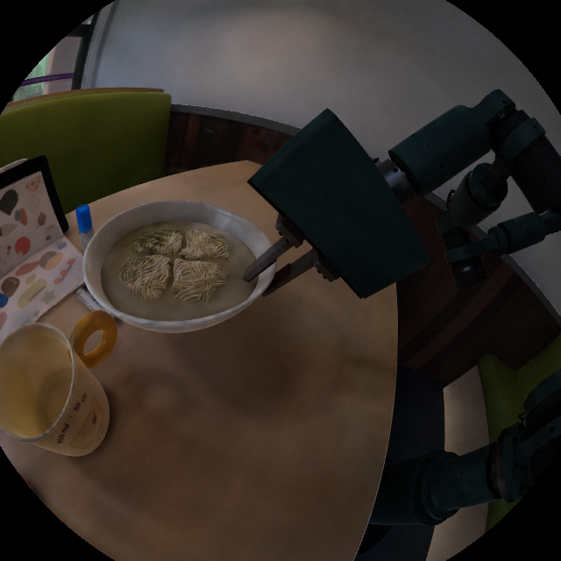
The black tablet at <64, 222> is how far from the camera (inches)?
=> approximately 10.9 inches
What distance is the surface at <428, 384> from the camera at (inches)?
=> approximately 47.6 inches
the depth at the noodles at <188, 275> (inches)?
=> approximately 8.3 inches
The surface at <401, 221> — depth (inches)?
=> approximately 5.9 inches
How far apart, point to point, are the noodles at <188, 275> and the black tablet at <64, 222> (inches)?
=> approximately 13.7 inches
